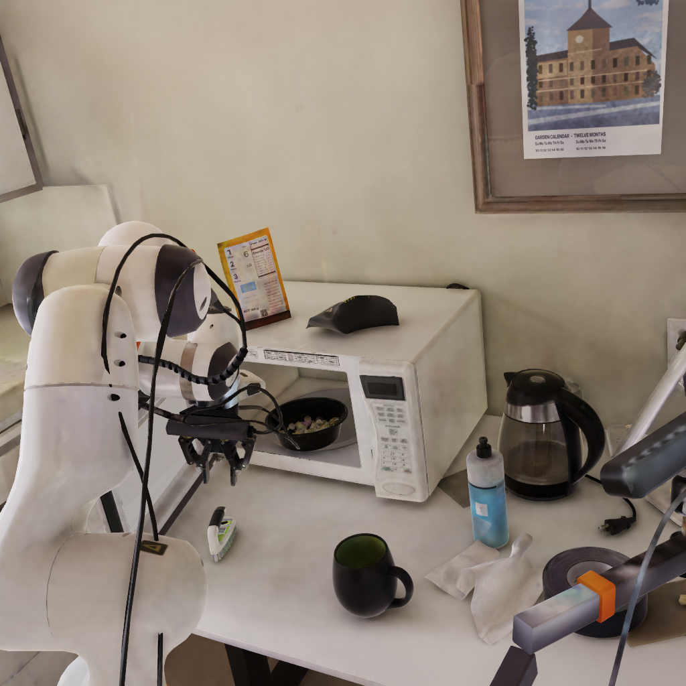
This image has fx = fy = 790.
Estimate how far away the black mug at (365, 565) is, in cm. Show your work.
True span ≈ 13.0 cm
Edge pixels: (355, 534), (382, 612)
Apparent span = √((382 - 355)² + (612 - 534)²) = 83 px
Depth = focal length × true span / apparent span = 790 × 13.0 / 83 = 123.7 cm
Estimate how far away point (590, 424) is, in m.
1.40
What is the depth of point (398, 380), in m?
1.43
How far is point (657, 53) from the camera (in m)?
1.38
